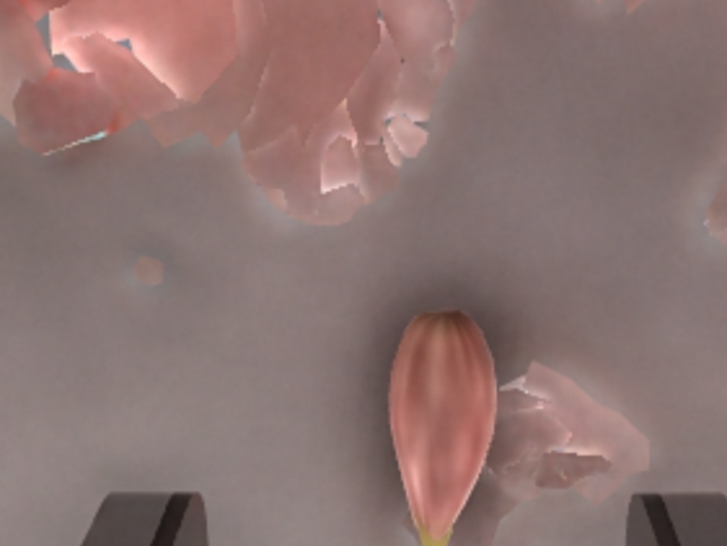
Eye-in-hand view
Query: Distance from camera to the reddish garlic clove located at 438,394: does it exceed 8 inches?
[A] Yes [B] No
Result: [B]
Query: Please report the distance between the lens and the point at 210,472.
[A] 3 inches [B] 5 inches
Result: [B]
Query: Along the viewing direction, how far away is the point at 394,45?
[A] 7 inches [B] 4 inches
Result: [B]
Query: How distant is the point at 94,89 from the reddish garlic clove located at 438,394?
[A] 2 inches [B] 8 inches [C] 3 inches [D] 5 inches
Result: [A]
